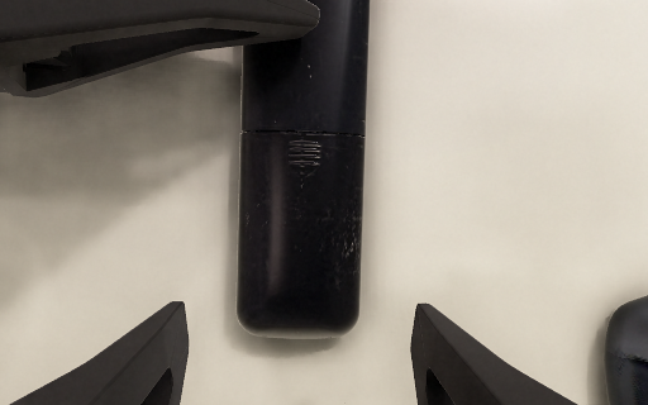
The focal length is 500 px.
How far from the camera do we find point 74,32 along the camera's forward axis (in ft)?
0.295

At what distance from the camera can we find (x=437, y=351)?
96 millimetres

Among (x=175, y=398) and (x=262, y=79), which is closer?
(x=175, y=398)

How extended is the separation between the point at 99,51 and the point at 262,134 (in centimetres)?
4.8

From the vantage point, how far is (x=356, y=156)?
0.147 m

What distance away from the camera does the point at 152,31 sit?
106 mm

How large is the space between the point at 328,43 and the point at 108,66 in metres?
0.060

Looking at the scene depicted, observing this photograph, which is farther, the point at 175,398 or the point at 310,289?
the point at 310,289

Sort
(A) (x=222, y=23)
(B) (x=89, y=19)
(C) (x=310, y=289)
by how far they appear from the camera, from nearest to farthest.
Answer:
1. (B) (x=89, y=19)
2. (A) (x=222, y=23)
3. (C) (x=310, y=289)

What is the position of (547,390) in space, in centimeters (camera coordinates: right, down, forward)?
(3.3, 2.7, 7.3)

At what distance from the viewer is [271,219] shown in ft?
0.466

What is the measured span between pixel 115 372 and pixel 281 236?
70 millimetres

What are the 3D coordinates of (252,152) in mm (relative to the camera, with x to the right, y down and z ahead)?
(-21, -14, 144)

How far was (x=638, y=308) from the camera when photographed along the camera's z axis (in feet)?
0.512

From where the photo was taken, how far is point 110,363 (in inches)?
3.10

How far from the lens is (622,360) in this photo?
155 mm
